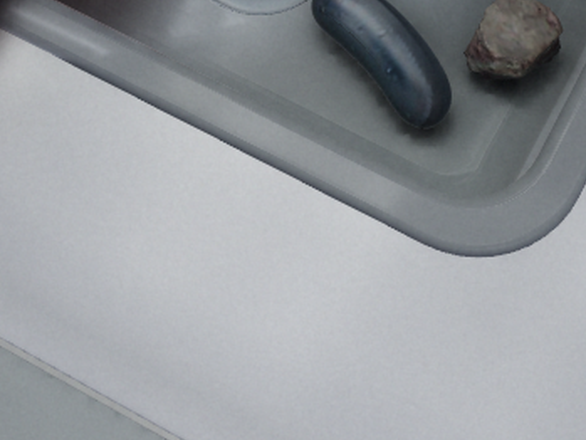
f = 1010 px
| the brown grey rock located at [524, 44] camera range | 36.4 centimeters. |
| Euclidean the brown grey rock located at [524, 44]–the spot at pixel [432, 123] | 4.4 centimeters. |
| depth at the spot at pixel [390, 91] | 37.0 centimeters. |
